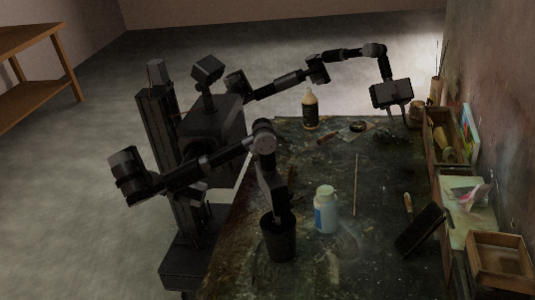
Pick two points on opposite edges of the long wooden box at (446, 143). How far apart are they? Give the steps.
Actual size ≈ 12.3 cm
Edge pixels: (425, 148), (462, 141)
Size in the image = sqrt((462 - 425)^2 + (148 - 141)^2) = 38 px
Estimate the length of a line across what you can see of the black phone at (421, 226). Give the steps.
Actual size ≈ 17.3 cm
Edge pixels: (397, 251), (440, 208)
Size in the image = sqrt((440 - 397)^2 + (251 - 208)^2) = 61 px
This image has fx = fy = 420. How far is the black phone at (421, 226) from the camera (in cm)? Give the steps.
Distance = focal length * actual size / size in the image = 420 * 17.3 / 61 = 119.1 cm
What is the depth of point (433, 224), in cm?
112.1
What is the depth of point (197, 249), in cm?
205.6
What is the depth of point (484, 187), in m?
1.098
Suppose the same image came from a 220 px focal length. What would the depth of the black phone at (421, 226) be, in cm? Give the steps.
Distance = focal length * actual size / size in the image = 220 * 17.3 / 61 = 62.4 cm
